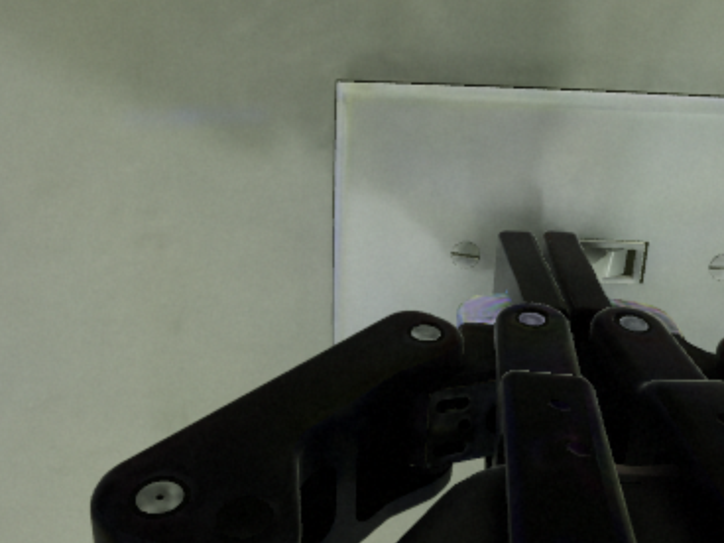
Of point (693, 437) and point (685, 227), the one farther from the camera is point (685, 227).
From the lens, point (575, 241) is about 159 millimeters away.
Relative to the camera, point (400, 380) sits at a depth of 110 millimeters.
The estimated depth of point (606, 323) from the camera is 123 millimeters.
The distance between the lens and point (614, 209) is 171 millimeters.
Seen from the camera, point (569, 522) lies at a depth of 77 millimeters.
